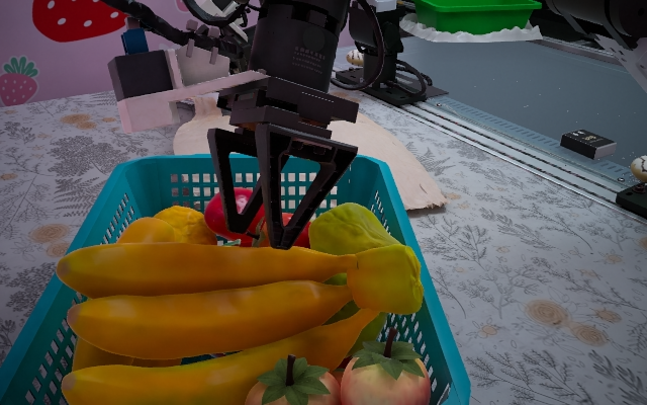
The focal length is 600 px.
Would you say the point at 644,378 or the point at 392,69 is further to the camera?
the point at 392,69

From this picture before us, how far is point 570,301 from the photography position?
0.573 m

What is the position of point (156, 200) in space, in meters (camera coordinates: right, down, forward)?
(-0.166, -0.002, 0.595)

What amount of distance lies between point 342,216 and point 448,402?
0.188m

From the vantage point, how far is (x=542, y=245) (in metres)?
0.660

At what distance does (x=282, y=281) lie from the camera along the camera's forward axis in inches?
15.85

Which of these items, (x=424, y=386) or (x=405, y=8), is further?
(x=405, y=8)

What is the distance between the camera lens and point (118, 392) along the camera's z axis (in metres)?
0.305

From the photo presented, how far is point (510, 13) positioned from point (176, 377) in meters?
1.394

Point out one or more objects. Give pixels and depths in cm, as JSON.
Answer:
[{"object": "small black box", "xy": [597, 143], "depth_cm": 86.4}, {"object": "white wavy-edged liner", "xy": [430, 34], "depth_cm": 146.0}]

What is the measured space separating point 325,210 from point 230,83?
0.855ft

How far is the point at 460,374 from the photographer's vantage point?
0.338 meters

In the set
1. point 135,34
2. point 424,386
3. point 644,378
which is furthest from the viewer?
point 644,378

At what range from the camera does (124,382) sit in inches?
12.21

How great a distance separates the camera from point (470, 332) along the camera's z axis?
53.0cm

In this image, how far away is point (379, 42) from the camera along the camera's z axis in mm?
420

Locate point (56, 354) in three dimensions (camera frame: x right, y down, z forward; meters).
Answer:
(-0.168, 0.096, 0.377)

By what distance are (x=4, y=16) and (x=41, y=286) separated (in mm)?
647
